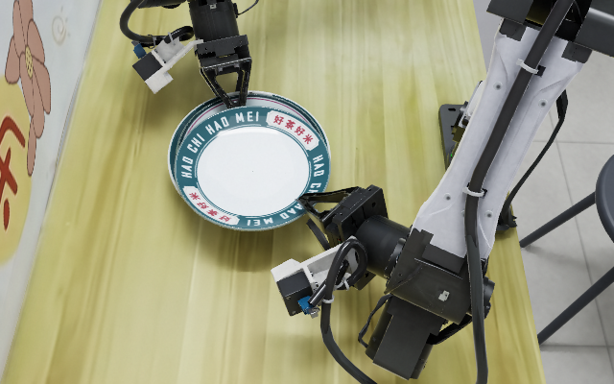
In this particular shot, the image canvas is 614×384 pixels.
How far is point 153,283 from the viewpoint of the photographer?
2.467 feet

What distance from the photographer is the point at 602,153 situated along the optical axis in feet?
5.946

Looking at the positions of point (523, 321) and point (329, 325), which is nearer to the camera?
point (329, 325)

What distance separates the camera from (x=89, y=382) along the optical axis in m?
0.690

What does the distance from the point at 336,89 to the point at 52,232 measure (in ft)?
1.414

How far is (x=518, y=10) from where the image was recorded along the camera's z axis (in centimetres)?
42.6

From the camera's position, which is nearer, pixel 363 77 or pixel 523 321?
pixel 523 321

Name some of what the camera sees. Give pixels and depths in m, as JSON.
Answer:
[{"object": "stool", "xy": [602, 191], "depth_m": 1.191}, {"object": "green rimmed white plate", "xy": [266, 170], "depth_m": 0.783}]

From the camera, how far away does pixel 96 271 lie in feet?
2.481

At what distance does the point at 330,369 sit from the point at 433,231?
0.283m

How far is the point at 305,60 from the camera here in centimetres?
94.5

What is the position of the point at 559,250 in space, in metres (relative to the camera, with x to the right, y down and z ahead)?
(0.656, 0.151, 1.644)

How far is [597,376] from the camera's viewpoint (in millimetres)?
1478

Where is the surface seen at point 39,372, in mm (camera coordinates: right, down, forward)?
(-292, 197, 693)

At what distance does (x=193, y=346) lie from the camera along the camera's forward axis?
0.716 meters

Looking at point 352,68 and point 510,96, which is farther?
point 352,68

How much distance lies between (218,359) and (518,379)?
340 mm

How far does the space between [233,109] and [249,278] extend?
0.713 feet
